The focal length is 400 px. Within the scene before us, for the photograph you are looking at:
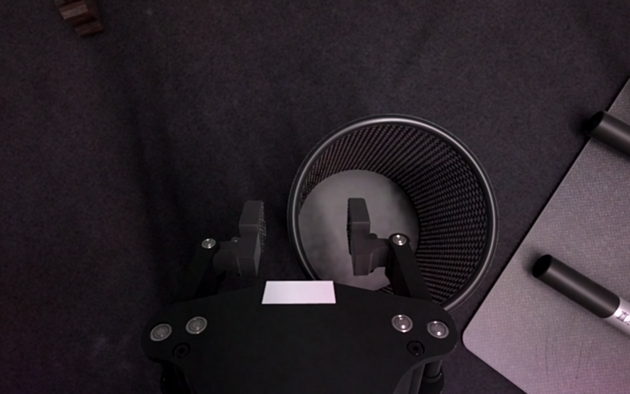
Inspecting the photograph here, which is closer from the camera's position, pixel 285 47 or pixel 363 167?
pixel 363 167

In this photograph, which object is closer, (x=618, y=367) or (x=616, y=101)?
(x=618, y=367)

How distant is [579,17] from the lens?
28.3 centimetres

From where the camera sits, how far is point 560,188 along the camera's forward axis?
0.866 ft

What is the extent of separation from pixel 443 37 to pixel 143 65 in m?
0.210

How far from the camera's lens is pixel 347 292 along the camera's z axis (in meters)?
0.126

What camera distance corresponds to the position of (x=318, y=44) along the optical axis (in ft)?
0.915

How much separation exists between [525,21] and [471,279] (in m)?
0.215

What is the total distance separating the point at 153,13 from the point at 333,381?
0.911 ft

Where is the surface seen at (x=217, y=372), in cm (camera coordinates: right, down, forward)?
(-2.5, 4.6, 10.4)

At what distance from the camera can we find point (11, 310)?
255 millimetres

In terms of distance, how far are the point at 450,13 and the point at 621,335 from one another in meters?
0.241

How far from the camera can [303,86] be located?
275mm

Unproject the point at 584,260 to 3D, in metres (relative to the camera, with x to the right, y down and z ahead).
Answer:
(0.174, 0.041, 0.258)

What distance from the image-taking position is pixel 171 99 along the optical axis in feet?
0.897

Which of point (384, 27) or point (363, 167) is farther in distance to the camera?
point (384, 27)

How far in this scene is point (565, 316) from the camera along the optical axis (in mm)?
254

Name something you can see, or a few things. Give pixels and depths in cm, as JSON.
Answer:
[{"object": "black mesh pen holder", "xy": [314, 190], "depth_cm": 26.0}, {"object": "black silver marker", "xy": [617, 311], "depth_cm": 23.7}]
